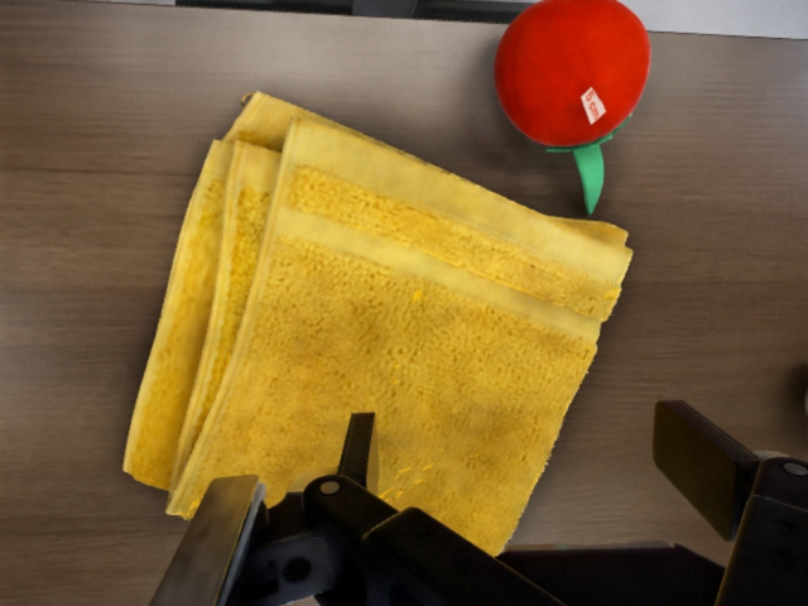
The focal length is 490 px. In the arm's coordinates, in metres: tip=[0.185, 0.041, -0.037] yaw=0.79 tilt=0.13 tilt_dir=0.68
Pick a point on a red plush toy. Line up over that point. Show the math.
Red plush toy: at (563, 56)
Where the gripper would land: (471, 366)
Offset right in the image ≈ 0.025 m
Offset up in the image ≈ 0.114 m
Image right, in the arm's axes = (cos(yaw), sin(yaw)) = (cos(0.79), sin(0.79)) = (0.704, 0.710)
Image up, in the arm's axes = (-sin(yaw), cos(yaw)) = (-0.710, 0.704)
Move = offset right × image right + offset up × image up = 0.025 × (0.704, 0.710) + 0.114 × (-0.710, 0.704) = (-0.063, 0.098) m
Goal = tip + move = (0.185, 0.041) + (-0.063, 0.098) = (0.122, 0.139) m
Length of the move = √((-0.063)² + 0.098²) = 0.117 m
Already lined up (within 0.02 m)? 0.117 ≥ 0.02, so no
